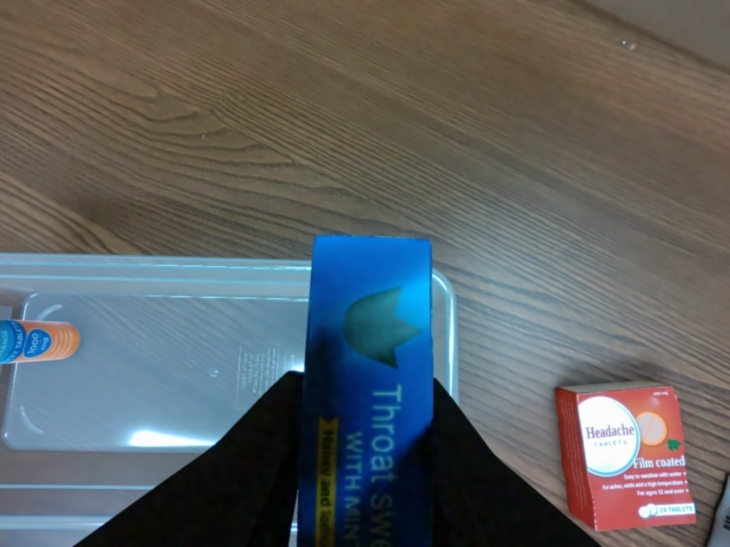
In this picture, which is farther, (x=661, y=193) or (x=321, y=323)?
(x=661, y=193)

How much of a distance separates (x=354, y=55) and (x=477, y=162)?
0.462 feet

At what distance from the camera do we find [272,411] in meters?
0.077

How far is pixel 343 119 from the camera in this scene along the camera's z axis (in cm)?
32.7

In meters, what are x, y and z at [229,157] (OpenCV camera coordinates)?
(-0.111, -0.095, 0.319)

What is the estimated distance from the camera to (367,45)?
0.338 meters

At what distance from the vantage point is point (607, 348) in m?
0.300

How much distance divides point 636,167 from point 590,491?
0.832ft

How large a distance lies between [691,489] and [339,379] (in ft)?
1.146

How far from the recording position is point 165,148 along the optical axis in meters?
0.320

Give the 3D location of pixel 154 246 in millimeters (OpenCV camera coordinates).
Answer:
(-166, -21, 307)

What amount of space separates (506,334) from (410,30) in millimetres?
272

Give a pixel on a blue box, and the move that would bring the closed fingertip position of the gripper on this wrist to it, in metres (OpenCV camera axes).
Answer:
(392, 367), offset (0.007, -0.013, -0.023)

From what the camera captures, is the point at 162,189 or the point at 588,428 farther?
the point at 162,189

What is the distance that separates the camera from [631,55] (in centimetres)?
34.1

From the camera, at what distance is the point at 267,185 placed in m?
0.316

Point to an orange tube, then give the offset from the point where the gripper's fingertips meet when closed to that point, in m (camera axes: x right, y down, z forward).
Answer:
(44, 336), offset (-0.210, 0.010, 0.156)

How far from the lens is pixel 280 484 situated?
8.4 centimetres

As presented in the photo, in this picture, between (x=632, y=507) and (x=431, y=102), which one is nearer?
(x=632, y=507)
